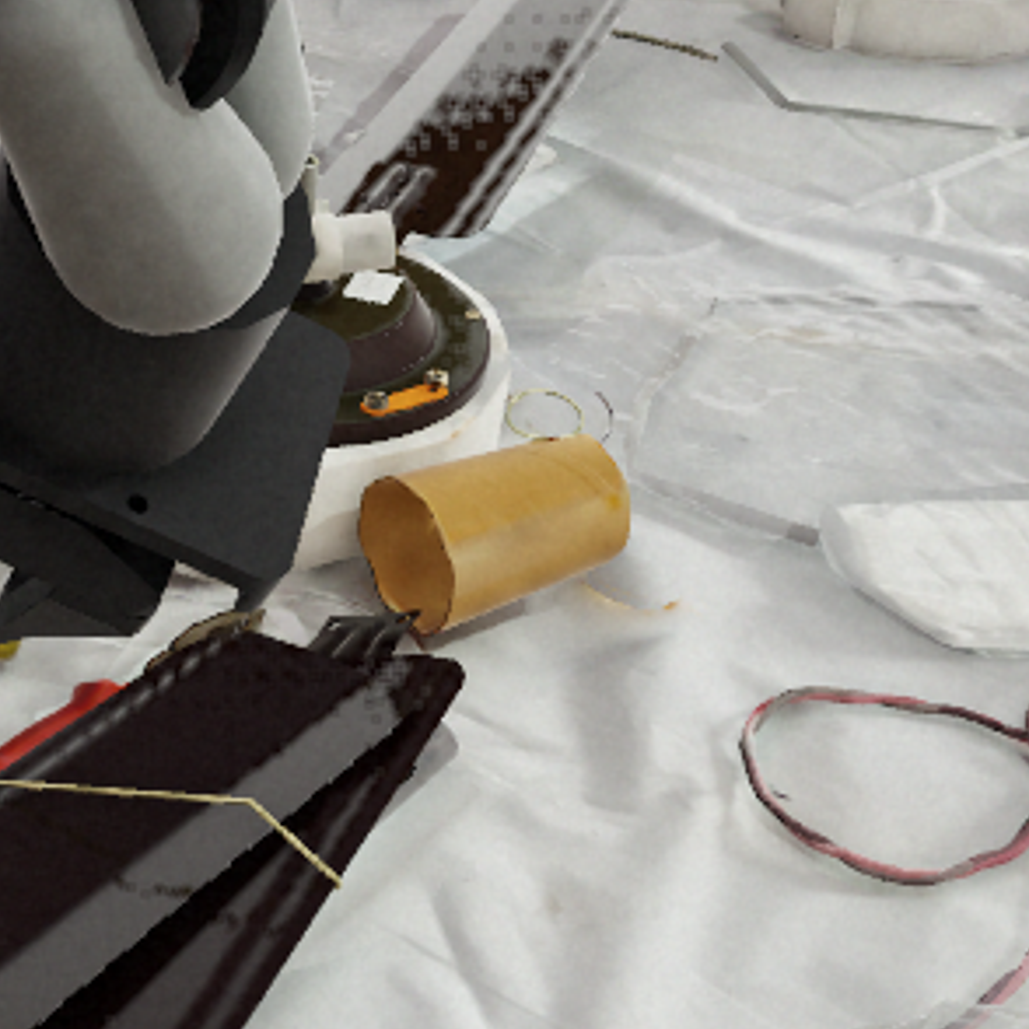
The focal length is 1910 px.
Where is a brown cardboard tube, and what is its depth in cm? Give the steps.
Pixel: (453, 540)
Opposite edges: (371, 568), (622, 479)
Span in pixels = √((622 - 371)² + (568 - 479)²) = 266 px
Physical span ≈ 11.8 cm
Depth = focal length · physical span / span in pixels = 1910 · 11.8 / 266 = 84.7 cm
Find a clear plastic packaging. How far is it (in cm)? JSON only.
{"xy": [880, 407], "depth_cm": 95.5}
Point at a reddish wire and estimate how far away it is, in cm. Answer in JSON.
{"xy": [1013, 978], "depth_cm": 65.7}
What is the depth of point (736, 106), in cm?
133.8
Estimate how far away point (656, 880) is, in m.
0.708
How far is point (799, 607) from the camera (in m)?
0.855
